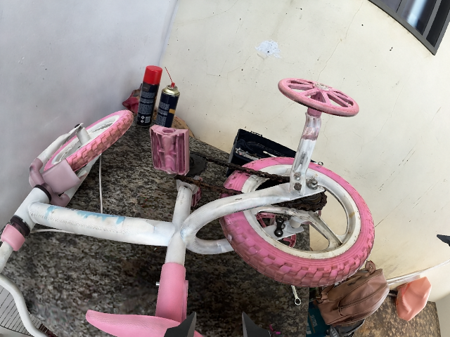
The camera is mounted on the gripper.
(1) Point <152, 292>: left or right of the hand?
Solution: Left for point <152, 292>.
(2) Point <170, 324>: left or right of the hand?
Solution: Left for point <170, 324>.
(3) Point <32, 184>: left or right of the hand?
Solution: Left for point <32, 184>.
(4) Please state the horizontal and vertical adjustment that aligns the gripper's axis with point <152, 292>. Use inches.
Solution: You'd move 5.0 inches to the left and 3.7 inches down.
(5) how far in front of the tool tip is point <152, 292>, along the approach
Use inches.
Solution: It's 8.0 inches.
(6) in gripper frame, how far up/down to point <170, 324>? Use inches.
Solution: The TCP, moving up or down in the gripper's frame to center on point <170, 324>, needs to go 0.9 inches down.
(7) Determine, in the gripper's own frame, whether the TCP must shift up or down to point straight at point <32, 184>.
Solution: In the gripper frame, pointing straight at point <32, 184> requires the gripper to move up.
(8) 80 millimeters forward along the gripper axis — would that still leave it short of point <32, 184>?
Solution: yes
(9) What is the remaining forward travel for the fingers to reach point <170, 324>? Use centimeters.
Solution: About 1.3 centimeters.
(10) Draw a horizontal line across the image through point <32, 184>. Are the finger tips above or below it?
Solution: In the image, the finger tips are below point <32, 184>.
